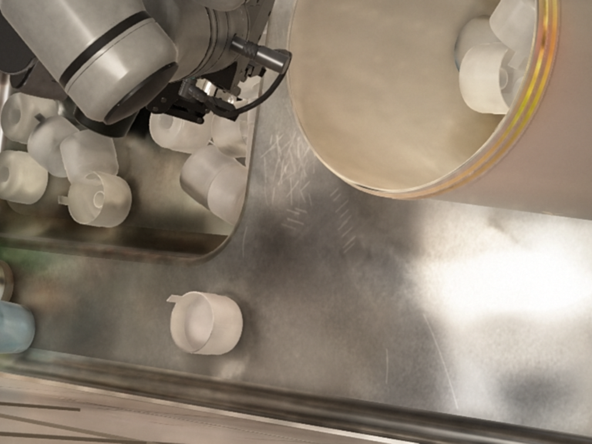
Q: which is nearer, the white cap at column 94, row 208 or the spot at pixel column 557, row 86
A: spot at pixel column 557, row 86
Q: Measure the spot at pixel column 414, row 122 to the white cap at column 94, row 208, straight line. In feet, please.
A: 2.2
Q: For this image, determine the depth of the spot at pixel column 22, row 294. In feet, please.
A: 7.1
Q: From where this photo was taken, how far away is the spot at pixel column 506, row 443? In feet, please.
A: 5.8
